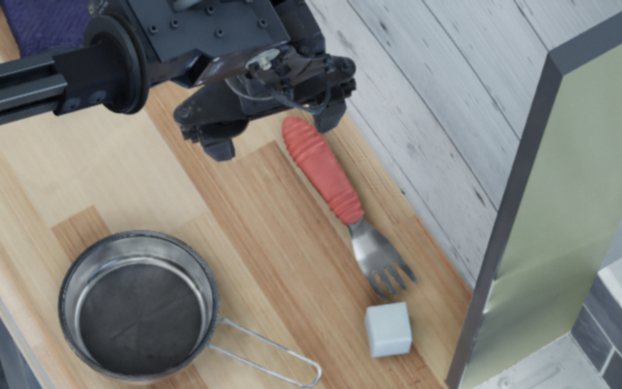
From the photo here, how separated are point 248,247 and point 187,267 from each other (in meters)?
0.041

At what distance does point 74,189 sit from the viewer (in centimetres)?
122.5

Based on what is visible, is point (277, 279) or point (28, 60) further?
point (277, 279)

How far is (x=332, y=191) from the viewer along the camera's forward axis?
3.985 feet

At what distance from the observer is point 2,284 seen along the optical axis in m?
1.197

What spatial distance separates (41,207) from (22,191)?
0.016 metres

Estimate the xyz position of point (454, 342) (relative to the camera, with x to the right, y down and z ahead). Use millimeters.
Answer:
(87, 90, 1193)

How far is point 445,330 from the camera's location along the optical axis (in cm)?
119.6

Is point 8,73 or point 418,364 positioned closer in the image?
point 8,73

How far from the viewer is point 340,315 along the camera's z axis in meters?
1.197

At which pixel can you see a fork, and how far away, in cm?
[320,176], 121.8 cm

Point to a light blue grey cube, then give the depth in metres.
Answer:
(397, 329), 1.170 metres

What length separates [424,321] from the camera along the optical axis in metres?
1.198

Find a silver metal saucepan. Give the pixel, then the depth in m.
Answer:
[172,306], 1.194 m

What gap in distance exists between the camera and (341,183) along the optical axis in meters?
1.216

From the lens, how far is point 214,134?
3.504ft

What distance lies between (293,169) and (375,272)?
86 mm

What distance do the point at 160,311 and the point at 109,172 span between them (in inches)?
3.90

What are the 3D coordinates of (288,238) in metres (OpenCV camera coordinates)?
(-0.014, 0.027, 1.217)
